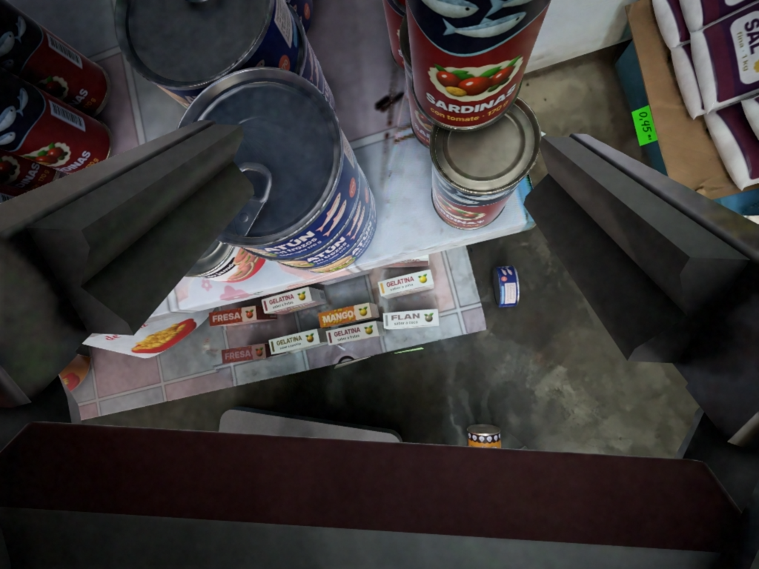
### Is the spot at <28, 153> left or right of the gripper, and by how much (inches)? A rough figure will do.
left by 11in

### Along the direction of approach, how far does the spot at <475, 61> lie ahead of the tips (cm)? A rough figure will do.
around 4cm

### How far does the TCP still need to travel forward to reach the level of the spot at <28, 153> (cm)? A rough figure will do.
around 15cm

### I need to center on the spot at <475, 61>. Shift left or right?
right

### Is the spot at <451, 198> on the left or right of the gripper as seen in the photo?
right

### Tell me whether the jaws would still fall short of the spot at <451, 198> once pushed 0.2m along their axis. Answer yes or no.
no

